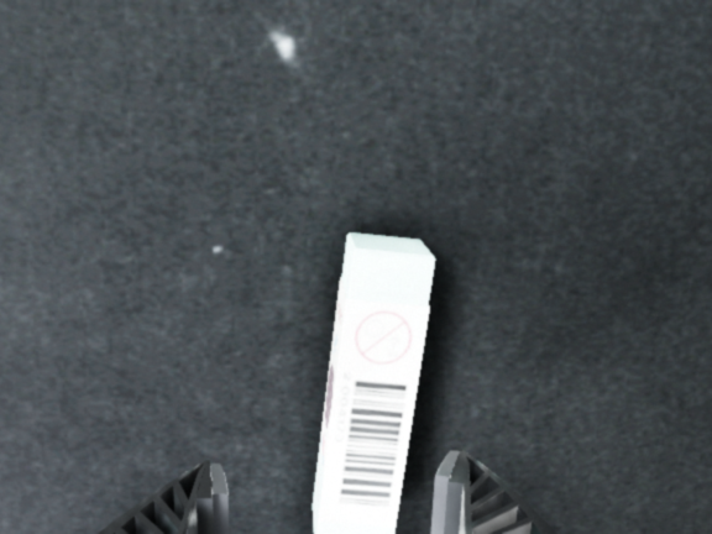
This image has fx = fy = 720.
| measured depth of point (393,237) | 13.7cm. |
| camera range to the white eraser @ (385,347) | 12.9cm. |
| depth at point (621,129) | 13.8cm. |
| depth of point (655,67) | 13.6cm. |
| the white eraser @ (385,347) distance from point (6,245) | 7.3cm. |
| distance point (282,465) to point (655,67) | 10.6cm. |
